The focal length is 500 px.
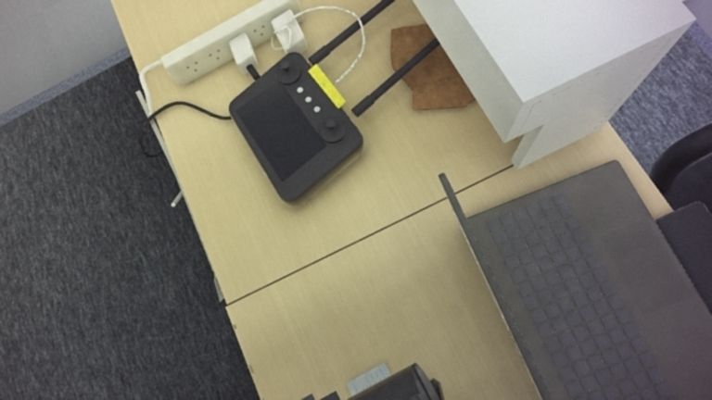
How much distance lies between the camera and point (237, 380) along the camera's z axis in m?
1.32

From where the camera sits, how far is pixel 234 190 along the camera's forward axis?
70.9 cm

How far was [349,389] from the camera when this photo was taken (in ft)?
2.01

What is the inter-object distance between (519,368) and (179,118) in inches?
23.20

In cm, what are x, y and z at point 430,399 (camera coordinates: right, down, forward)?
(5.6, 14.9, 37.0)

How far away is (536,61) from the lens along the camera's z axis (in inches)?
18.31

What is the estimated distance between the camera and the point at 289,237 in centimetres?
68.0

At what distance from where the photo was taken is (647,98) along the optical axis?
145.0 centimetres

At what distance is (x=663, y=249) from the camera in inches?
24.14

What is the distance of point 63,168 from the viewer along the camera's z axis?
5.120 ft

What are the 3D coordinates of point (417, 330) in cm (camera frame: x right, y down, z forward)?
(7.8, 16.5, 62.8)

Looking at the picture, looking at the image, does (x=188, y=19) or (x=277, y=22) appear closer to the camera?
(x=277, y=22)

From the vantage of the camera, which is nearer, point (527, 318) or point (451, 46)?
point (451, 46)

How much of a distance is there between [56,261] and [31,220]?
0.17 meters

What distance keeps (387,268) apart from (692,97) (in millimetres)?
1279

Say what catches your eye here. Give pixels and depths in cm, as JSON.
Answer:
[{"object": "white power strip", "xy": [244, 34], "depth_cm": 73.4}, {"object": "black remote controller", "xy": [297, 100], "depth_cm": 69.7}]

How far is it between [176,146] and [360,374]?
1.378 feet
